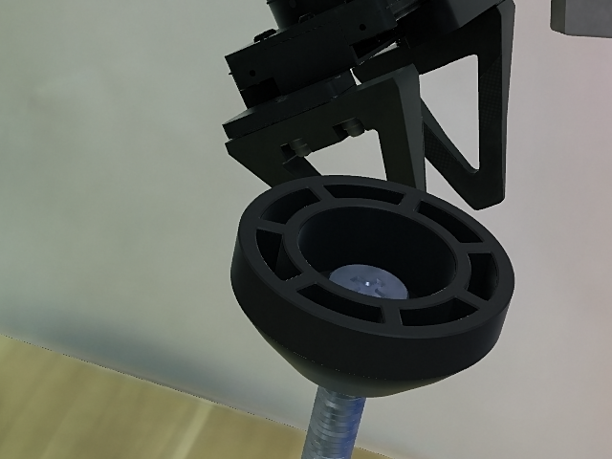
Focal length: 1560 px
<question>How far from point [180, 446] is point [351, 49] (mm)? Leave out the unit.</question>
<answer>383</answer>
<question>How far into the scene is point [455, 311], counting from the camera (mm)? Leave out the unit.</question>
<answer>303</answer>
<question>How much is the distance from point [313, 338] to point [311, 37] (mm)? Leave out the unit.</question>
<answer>249</answer>
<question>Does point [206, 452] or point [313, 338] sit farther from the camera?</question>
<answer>point [206, 452]</answer>
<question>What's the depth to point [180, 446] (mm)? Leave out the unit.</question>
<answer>850</answer>
